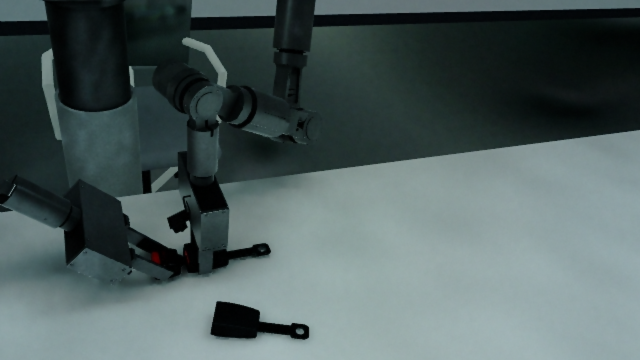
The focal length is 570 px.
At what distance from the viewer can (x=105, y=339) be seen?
0.876 metres

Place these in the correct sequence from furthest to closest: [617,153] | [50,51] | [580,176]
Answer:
[50,51] > [617,153] > [580,176]

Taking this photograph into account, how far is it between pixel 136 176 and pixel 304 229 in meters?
0.427

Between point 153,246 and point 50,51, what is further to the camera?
point 50,51

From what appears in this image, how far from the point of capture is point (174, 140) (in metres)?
1.807

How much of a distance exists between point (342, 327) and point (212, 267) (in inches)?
9.90

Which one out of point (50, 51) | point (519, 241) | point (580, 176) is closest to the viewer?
point (519, 241)

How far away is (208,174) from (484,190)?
708 millimetres

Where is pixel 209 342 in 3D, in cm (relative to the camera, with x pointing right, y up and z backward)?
(-17.3, -25.5, -89.6)

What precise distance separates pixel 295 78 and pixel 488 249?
0.519m

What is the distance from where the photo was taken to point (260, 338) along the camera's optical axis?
914 mm

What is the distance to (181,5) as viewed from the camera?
1.983 m

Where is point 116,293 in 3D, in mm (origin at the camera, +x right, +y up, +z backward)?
(-338, -189, -948)

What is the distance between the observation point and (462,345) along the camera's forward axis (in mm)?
956

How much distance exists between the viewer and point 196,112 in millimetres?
818

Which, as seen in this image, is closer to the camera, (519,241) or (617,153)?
(519,241)

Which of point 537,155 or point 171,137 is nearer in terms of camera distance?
point 537,155

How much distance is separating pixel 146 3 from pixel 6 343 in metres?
1.400

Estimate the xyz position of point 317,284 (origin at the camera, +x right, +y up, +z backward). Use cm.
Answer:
(-0.4, -18.7, -102.3)

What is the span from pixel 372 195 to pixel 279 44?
390 mm

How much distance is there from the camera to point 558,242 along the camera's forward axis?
1207mm

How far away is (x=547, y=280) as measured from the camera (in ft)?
3.640

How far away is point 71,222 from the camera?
0.849m
